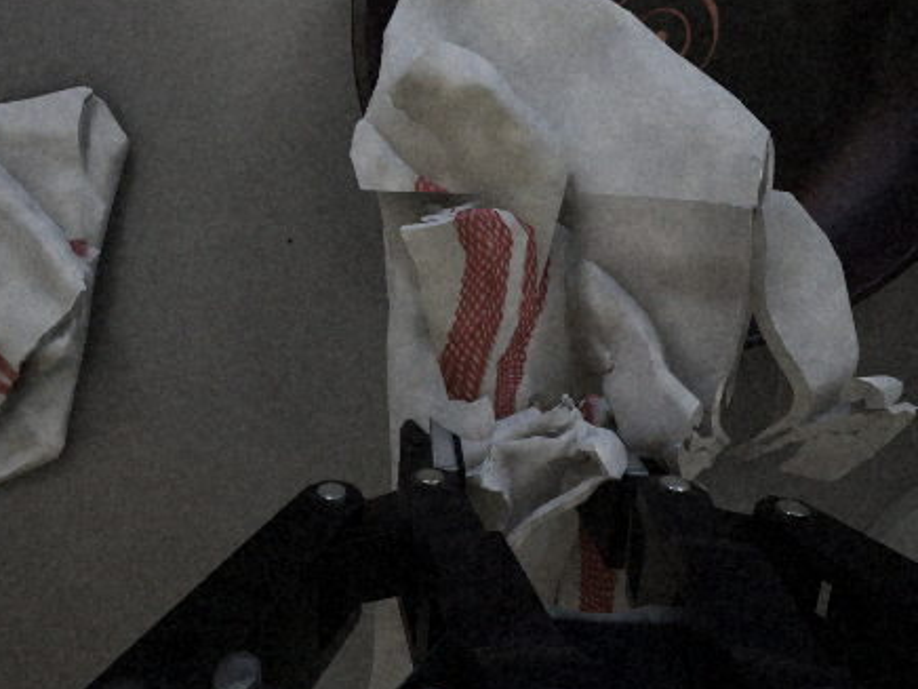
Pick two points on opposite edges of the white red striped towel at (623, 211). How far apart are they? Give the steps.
Real size ~ 10.0 cm
Edges: (387, 360), (763, 124)
Size in pixels = sqrt((763 - 387)**2 + (360 - 124)**2) = 444 px
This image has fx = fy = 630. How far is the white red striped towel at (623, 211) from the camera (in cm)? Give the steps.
Depth = focal length * real size / size in pixels = 630 * 10.0 / 444 = 14.2 cm
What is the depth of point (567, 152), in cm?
14.0
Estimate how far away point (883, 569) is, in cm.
9.6
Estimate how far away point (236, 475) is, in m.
0.396
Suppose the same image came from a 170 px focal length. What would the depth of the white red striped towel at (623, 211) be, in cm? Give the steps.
Depth = focal length * real size / size in pixels = 170 * 10.0 / 444 = 3.8 cm
